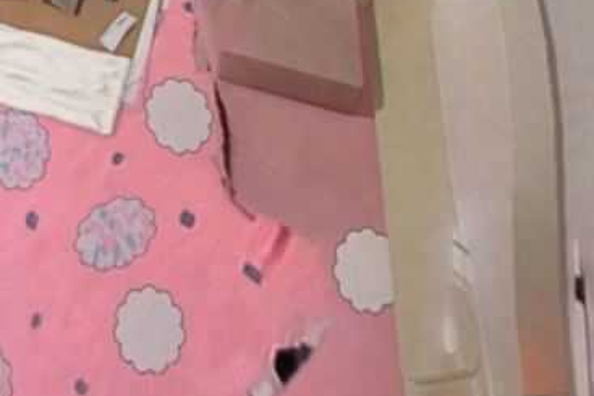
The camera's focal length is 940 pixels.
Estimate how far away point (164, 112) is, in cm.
249.5
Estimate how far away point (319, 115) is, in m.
2.484
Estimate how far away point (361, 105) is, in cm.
249.3
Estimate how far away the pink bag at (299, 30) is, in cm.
246.3
